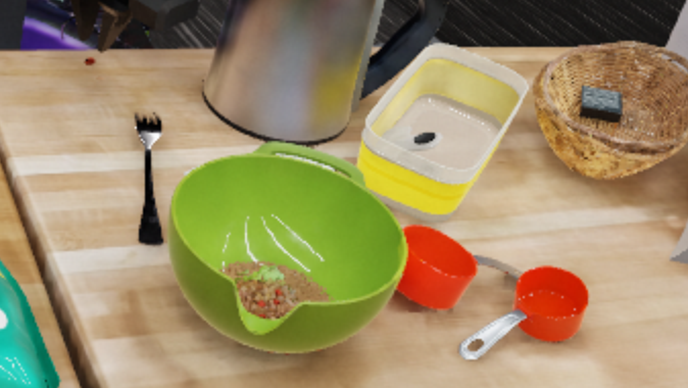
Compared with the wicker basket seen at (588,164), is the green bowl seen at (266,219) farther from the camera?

No.

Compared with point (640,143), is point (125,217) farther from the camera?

No.

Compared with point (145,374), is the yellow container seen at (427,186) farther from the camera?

Yes.

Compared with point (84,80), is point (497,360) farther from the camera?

No.

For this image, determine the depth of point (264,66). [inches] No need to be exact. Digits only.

47

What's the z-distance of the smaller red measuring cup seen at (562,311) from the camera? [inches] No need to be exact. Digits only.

44

